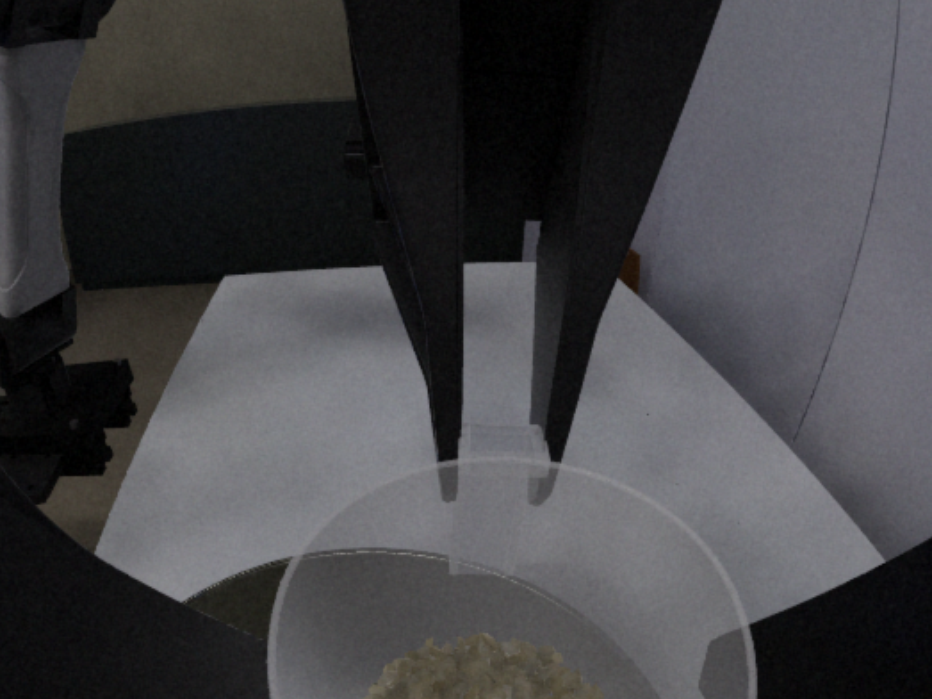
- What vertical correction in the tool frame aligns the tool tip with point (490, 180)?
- 9.7 cm up
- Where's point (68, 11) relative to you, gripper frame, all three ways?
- 23.2 cm left, 24.7 cm up, 17.0 cm forward
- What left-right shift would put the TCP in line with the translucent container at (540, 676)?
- 1.0 cm right
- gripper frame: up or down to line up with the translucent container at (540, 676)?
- down
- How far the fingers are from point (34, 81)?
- 36.7 cm
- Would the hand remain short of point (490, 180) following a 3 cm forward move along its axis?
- yep
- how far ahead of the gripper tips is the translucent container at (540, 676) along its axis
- 2.2 cm
